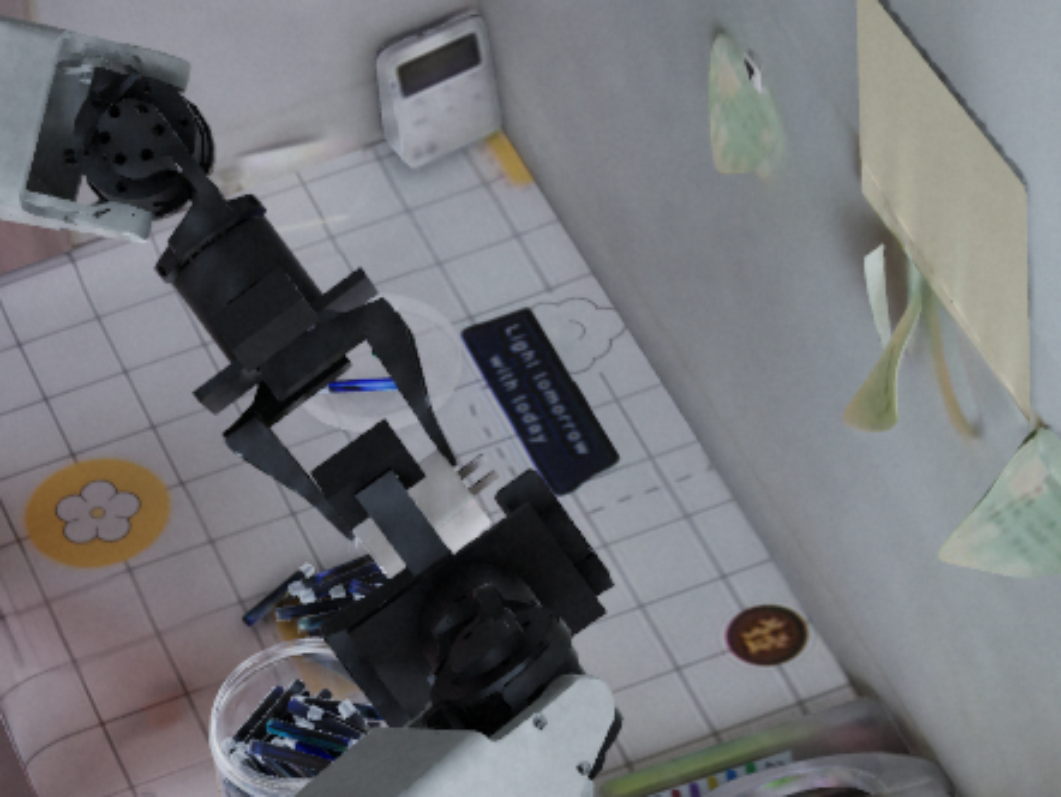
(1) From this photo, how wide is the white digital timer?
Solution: About 7 centimeters
